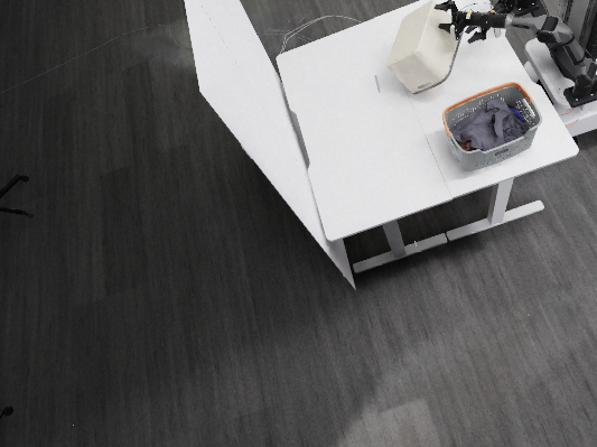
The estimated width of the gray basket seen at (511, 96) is 0.39 meters.
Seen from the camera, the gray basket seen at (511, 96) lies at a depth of 2.06 meters.
